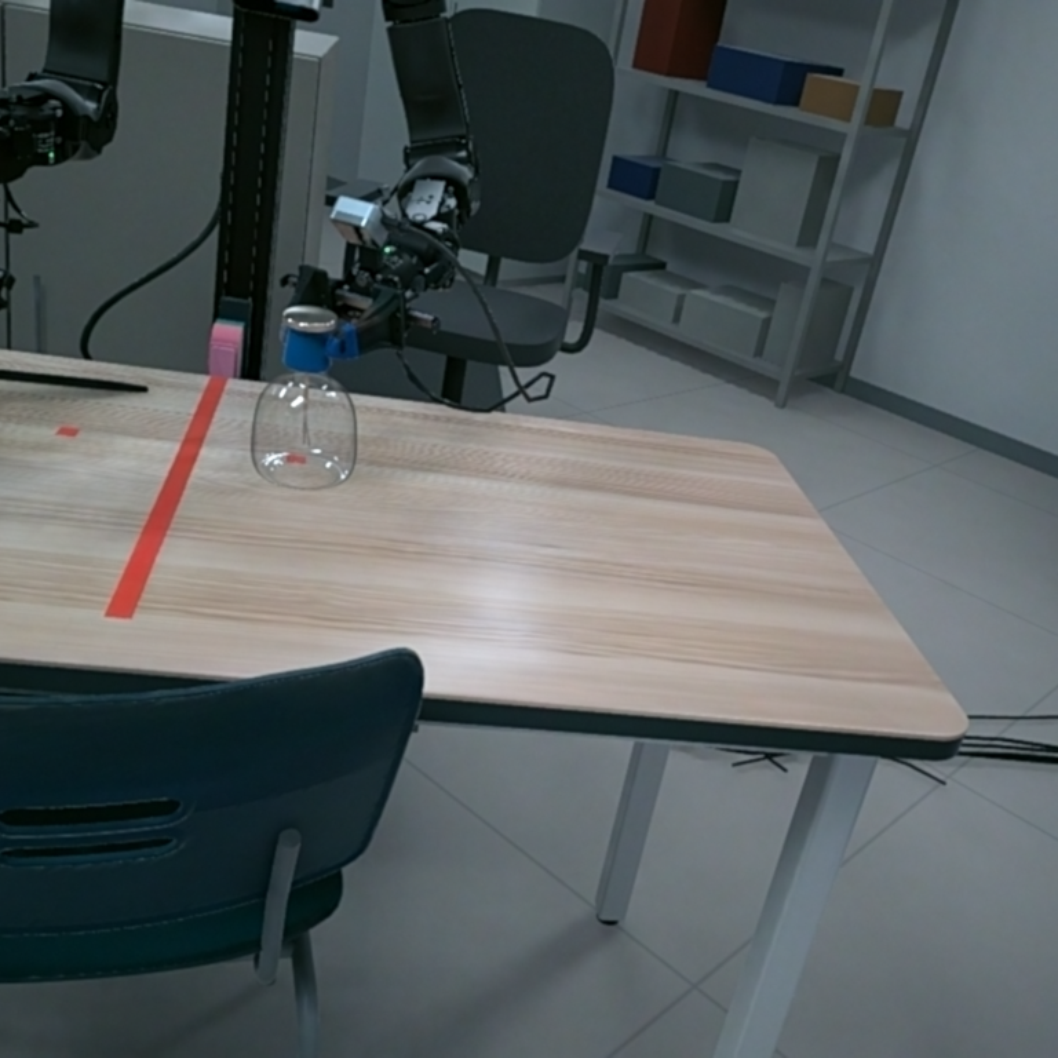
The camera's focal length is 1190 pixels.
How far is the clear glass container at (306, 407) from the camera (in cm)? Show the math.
Real size: about 10.5 cm
Edge pixels: (303, 371), (303, 490)
Size in the image = 490 - 371 = 119 px
Distance from the camera = focal length * real size / size in the image = 1190 * 10.5 / 119 = 105.0 cm
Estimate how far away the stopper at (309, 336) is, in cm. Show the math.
Real size: about 6.1 cm
Edge pixels: (309, 305), (309, 373)
Size in the image = 373 - 305 = 68 px
Distance from the camera = focal length * real size / size in the image = 1190 * 6.1 / 68 = 106.8 cm
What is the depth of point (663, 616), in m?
1.022
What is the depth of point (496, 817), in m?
1.860
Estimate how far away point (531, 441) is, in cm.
134.0
